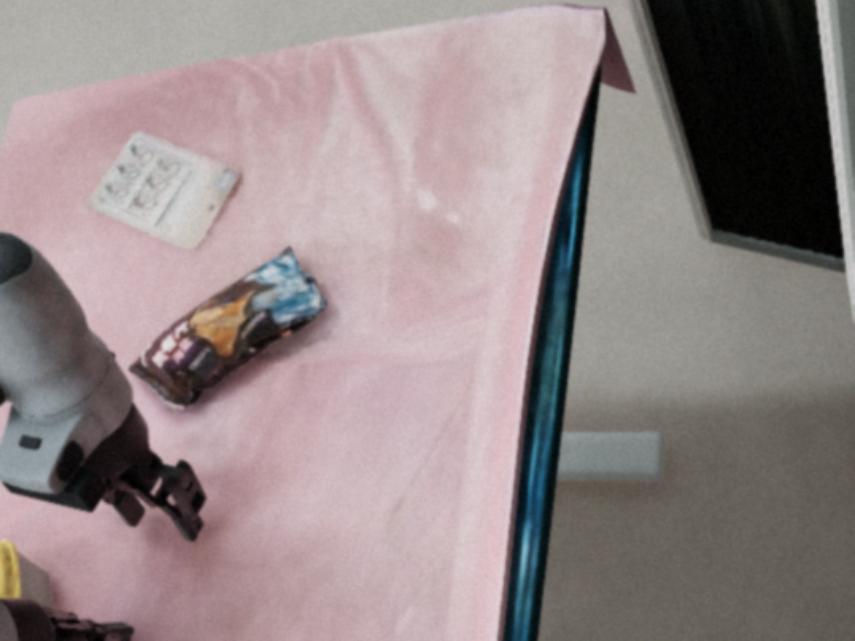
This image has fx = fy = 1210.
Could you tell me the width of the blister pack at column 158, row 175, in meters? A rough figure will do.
About 0.1 metres.
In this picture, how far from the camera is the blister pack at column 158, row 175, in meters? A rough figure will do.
About 1.3 metres.
